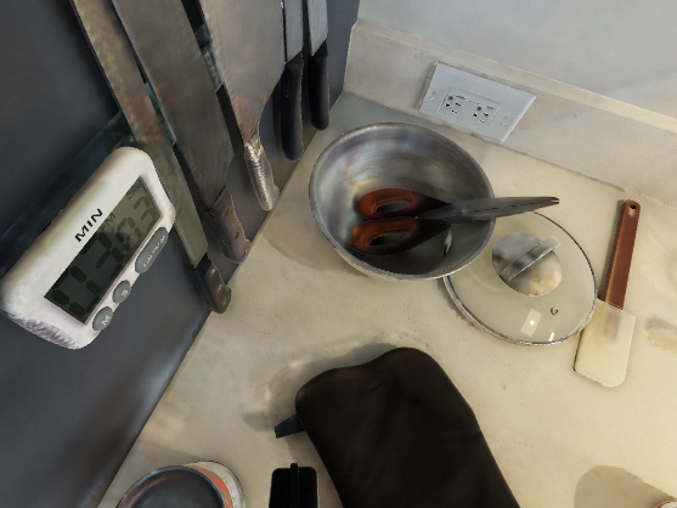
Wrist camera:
The distance between the lens and the kitchen timer located at x=109, y=237 is 16.7 cm.
Seen from the camera, of the spatula located at x=592, y=355 and the black oven mitt located at x=407, y=444 the further one is the spatula.
Measured from the camera, the utensil located at x=417, y=226 is 44.5 cm away.
The spatula located at x=592, y=355 and the point at x=141, y=226 sit about 46.0 cm from each other.
